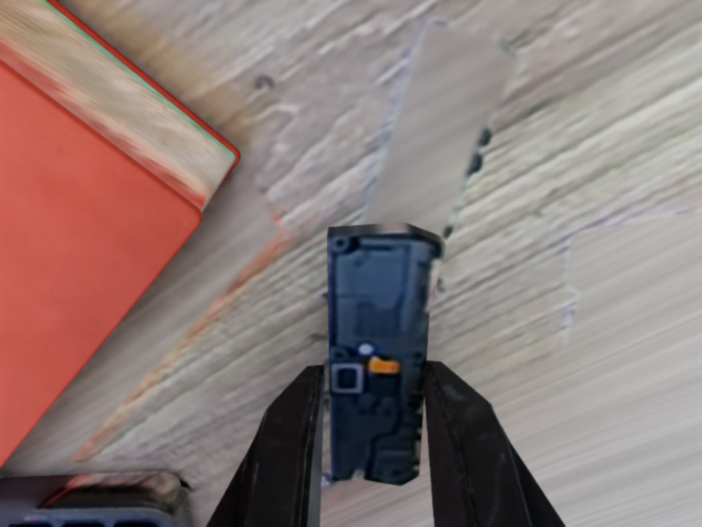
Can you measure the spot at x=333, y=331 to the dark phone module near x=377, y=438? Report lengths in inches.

~1.2 in.

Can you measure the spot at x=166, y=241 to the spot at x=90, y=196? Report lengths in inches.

~0.6 in.

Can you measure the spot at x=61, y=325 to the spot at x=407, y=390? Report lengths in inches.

~2.8 in.

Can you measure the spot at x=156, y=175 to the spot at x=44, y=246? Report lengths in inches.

~1.0 in.

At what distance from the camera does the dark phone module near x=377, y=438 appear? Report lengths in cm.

~11.1 cm.

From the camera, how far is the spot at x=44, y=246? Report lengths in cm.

~9.1 cm.

